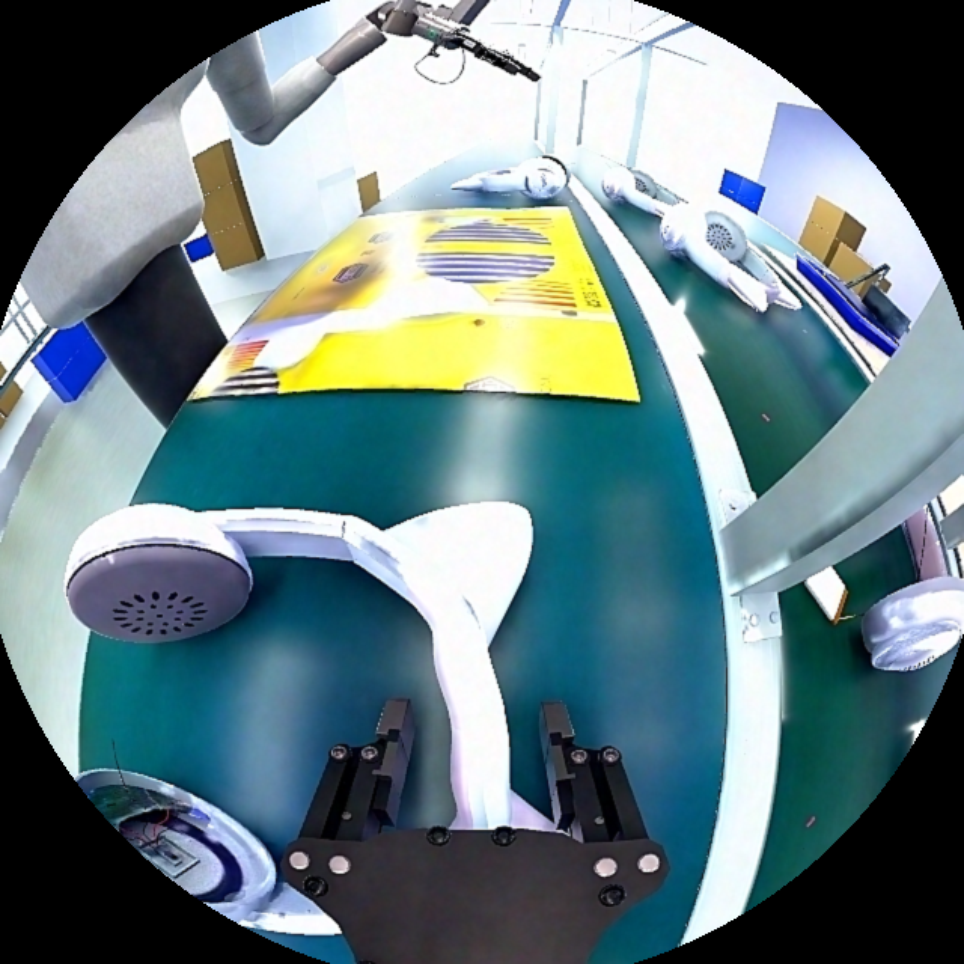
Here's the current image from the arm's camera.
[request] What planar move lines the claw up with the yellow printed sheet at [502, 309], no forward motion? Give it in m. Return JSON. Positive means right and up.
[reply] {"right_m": 0.019, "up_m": 0.195}
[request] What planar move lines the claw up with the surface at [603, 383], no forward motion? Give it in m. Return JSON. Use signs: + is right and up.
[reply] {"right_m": 0.082, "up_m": 0.129}
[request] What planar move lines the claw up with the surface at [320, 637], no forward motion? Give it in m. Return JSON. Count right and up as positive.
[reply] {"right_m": -0.072, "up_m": 0.010}
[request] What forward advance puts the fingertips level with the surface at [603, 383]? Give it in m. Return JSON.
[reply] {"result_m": 0.132}
